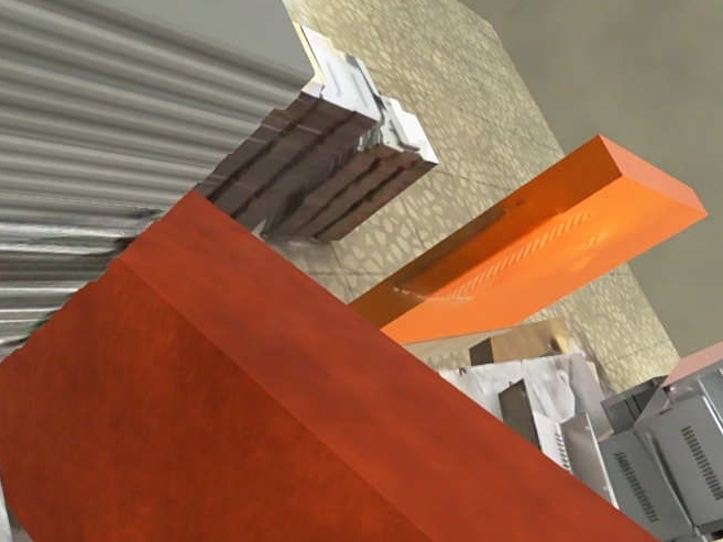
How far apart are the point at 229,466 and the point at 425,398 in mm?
225

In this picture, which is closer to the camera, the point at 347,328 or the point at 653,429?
the point at 347,328

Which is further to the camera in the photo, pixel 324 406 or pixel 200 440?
pixel 200 440

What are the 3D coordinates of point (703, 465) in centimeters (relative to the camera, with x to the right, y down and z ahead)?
(53.3, 30.4, 93.0)

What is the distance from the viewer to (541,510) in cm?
60.8

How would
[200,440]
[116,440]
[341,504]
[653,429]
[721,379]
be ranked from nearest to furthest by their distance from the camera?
[341,504], [200,440], [116,440], [653,429], [721,379]

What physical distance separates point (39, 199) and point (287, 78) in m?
0.12

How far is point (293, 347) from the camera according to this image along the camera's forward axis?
0.72 meters

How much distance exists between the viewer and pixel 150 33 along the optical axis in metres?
0.23

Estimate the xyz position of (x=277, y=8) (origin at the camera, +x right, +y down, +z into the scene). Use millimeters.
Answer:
(-37, -119, 296)

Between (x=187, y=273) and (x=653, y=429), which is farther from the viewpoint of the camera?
(x=653, y=429)

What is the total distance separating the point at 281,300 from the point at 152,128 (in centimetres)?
55.0

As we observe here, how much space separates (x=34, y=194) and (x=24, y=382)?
0.68 meters

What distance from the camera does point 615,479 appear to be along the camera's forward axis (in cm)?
100.9

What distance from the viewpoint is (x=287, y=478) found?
0.60 m

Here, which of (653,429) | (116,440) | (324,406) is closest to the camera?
(324,406)

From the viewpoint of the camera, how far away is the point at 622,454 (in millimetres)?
1006

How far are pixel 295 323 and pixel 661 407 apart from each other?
63.1 cm

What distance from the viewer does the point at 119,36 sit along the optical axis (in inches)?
9.02

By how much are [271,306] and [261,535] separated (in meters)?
0.27

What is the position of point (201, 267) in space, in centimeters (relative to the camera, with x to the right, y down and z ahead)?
(-19.6, -0.3, 81.7)

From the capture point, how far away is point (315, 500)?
0.58m

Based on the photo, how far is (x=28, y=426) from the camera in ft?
2.88
